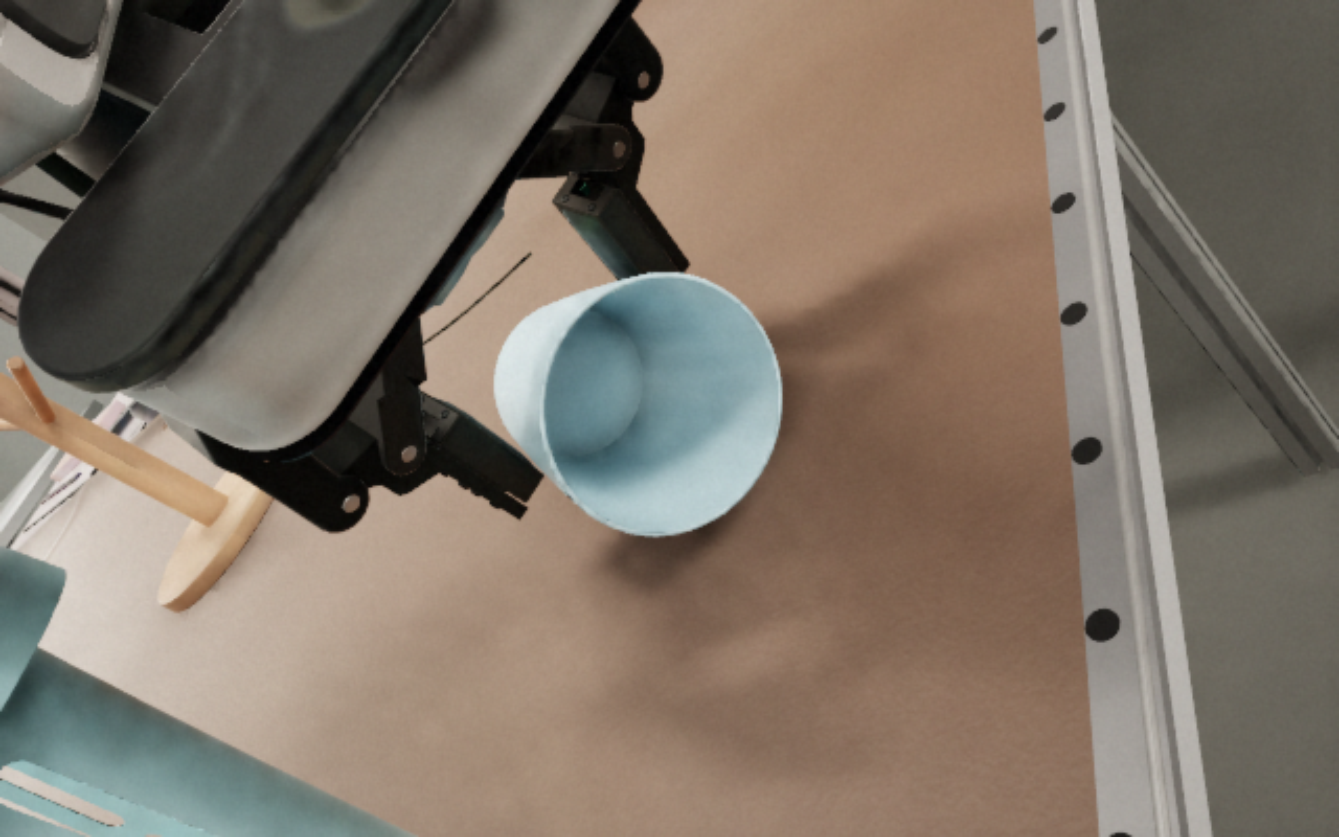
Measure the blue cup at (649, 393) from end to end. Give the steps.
Real size: about 7.4 cm
Endpoints: (562, 299), (742, 495)
Apparent size = sqrt((742 - 562)^2 + (495 - 299)^2) = 266 px
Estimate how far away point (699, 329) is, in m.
0.298
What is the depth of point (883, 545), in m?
0.226
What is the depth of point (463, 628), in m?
0.357
